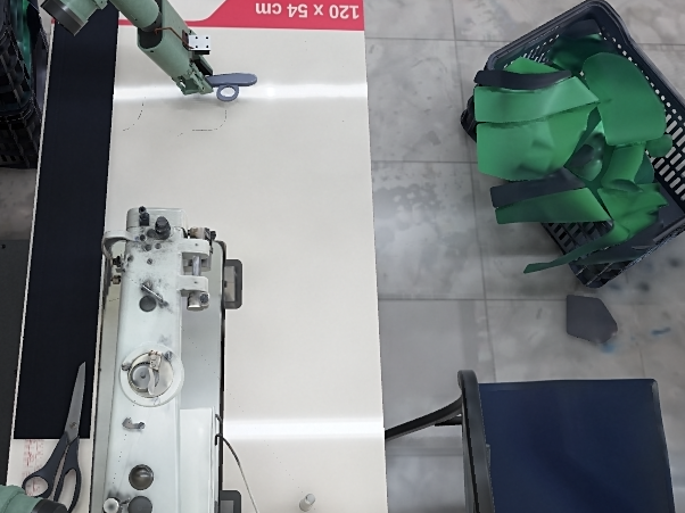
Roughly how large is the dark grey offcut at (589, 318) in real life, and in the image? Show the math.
Real size ≈ 11.6 cm
Edges: (566, 316), (615, 322)
Size in pixels = √((615 − 566)² + (322 − 316)²) = 49 px
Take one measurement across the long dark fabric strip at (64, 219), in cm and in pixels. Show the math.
Real size ≈ 10.7 cm
Edges: (35, 217), (104, 222)
Size in pixels = √((104 − 35)² + (222 − 217)²) = 69 px
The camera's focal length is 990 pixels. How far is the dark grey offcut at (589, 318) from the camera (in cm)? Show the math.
Distance from the camera = focal length × real size / size in pixels = 990 × 11.6 / 49 = 234.4 cm
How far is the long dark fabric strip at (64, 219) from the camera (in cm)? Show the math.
Distance from the camera = focal length × real size / size in pixels = 990 × 10.7 / 69 = 153.5 cm
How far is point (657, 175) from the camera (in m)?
2.52
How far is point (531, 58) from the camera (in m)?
2.46
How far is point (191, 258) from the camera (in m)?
1.34
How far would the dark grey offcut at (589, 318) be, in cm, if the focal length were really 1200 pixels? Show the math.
Distance from the camera = focal length × real size / size in pixels = 1200 × 11.6 / 49 = 284.1 cm
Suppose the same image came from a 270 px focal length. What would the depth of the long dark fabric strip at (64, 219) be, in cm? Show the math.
Distance from the camera = focal length × real size / size in pixels = 270 × 10.7 / 69 = 41.9 cm
